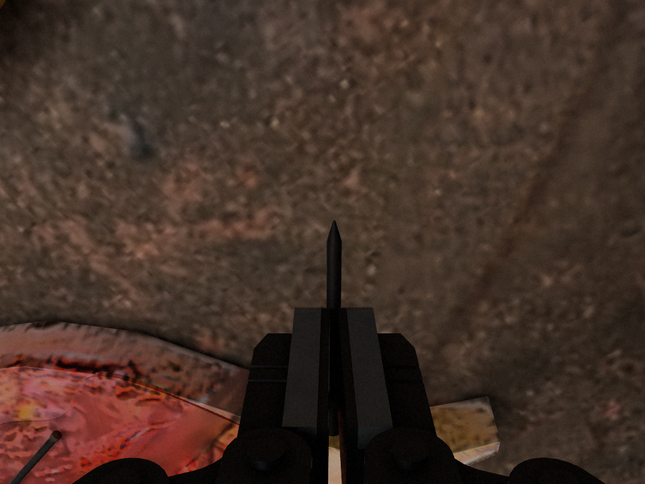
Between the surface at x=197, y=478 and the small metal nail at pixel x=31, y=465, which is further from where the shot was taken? The small metal nail at pixel x=31, y=465
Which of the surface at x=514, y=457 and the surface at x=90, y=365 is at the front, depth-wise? The surface at x=90, y=365
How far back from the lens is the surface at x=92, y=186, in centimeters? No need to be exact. Approximately 22 centimetres
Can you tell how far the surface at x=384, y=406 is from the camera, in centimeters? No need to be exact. Approximately 10 centimetres
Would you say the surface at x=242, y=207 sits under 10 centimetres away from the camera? No
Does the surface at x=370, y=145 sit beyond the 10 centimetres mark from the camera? Yes
